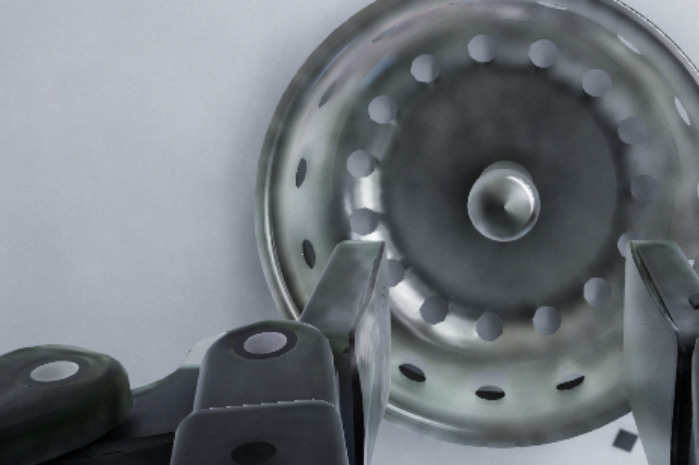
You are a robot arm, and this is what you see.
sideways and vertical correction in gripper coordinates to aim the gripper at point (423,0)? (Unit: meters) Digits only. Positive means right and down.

(-0.013, -0.039)

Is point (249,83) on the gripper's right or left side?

left

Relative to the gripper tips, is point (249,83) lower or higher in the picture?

higher

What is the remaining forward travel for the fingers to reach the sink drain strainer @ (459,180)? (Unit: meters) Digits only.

0.054

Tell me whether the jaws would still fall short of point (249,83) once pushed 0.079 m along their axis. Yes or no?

no

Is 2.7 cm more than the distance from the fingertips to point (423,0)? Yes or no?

no

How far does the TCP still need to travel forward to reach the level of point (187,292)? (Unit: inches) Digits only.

2.3

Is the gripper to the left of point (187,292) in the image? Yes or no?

no

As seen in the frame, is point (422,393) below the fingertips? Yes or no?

yes

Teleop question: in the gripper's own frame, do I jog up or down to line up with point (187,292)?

down

